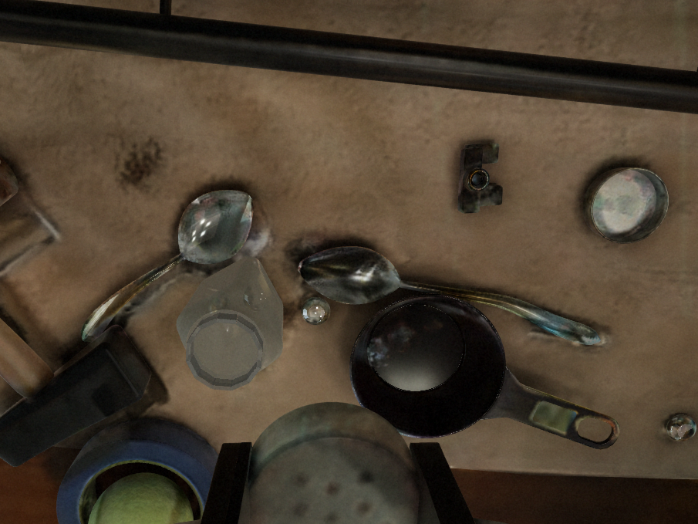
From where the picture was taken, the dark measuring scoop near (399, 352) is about 0.377 m away.
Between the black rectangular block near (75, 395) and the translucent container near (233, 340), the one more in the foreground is the translucent container.
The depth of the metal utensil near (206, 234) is 0.351 m.
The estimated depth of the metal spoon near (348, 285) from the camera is 0.366 m.
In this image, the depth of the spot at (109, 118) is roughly 0.336 m.
